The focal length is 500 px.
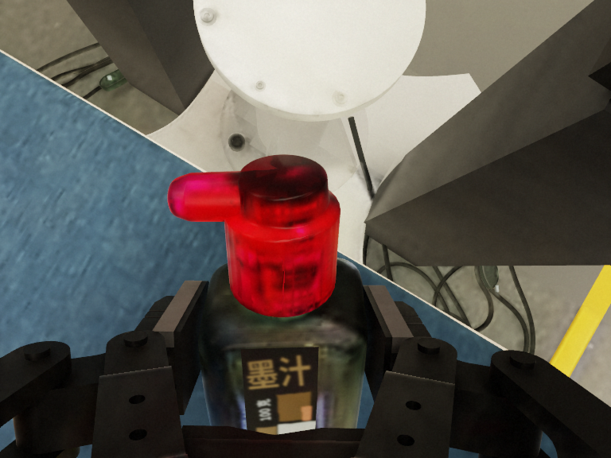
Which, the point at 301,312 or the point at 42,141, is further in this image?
the point at 42,141

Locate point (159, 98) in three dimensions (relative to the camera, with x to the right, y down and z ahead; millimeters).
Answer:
(-261, -234, 898)

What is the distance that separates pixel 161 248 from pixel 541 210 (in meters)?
0.302

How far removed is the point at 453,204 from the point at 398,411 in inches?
17.55

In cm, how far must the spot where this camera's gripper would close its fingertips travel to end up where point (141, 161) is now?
11.3

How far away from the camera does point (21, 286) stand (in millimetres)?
214

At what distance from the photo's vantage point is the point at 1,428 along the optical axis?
0.210 metres

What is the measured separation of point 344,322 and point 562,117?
8.91 inches

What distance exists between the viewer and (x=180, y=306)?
0.425ft

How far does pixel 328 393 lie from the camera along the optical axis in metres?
0.139

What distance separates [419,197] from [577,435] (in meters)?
0.474

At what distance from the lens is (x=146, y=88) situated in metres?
0.884

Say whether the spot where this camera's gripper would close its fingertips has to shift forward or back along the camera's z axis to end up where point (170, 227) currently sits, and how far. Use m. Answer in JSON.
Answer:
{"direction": "forward", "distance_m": 0.071}

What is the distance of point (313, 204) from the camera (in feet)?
0.378

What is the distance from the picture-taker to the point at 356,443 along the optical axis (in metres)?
0.080

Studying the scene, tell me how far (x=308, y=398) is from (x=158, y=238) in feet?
0.370

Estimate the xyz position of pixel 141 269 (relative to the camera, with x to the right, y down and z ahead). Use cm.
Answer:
(-7.2, 1.8, 21.9)

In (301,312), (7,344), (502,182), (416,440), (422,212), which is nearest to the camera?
(416,440)

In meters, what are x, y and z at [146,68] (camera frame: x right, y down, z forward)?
(-0.234, -0.236, 0.740)

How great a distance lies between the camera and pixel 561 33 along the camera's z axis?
1.299 feet

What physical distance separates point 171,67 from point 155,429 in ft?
2.289

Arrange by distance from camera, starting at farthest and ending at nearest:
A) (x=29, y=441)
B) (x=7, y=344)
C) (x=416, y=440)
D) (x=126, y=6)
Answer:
(x=126, y=6), (x=7, y=344), (x=29, y=441), (x=416, y=440)

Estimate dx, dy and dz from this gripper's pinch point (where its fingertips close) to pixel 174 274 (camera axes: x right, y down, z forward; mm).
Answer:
(-51, -7, 69)

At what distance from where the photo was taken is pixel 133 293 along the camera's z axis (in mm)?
218

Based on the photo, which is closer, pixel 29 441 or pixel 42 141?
pixel 29 441

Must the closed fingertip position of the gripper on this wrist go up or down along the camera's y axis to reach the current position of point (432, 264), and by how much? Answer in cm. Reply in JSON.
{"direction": "down", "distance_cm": 3.3}

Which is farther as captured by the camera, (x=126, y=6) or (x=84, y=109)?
(x=126, y=6)
